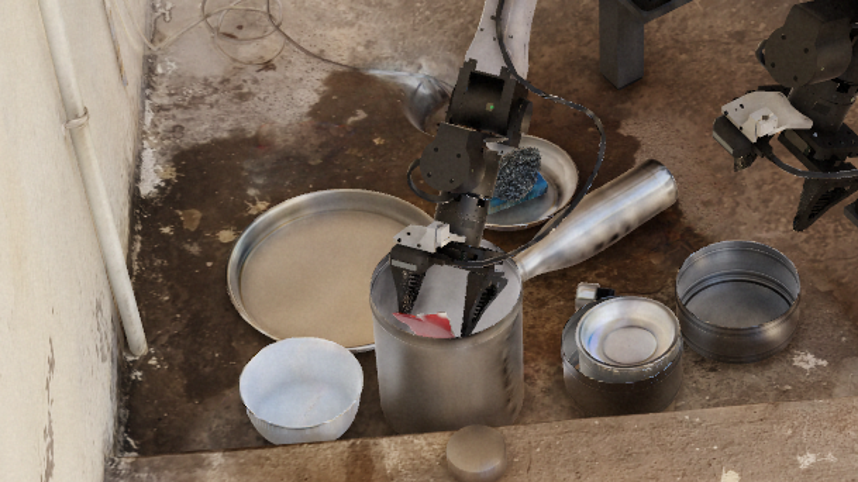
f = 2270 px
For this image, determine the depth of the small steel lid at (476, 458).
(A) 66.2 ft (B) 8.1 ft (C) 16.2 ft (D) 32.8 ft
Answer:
(B) 8.1 ft
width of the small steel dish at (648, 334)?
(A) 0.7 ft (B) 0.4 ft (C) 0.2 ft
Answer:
(B) 0.4 ft
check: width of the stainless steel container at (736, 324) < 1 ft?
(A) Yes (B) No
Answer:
(A) Yes
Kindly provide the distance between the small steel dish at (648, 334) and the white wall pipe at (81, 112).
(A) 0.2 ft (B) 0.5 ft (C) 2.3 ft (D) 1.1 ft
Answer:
(C) 2.3 ft
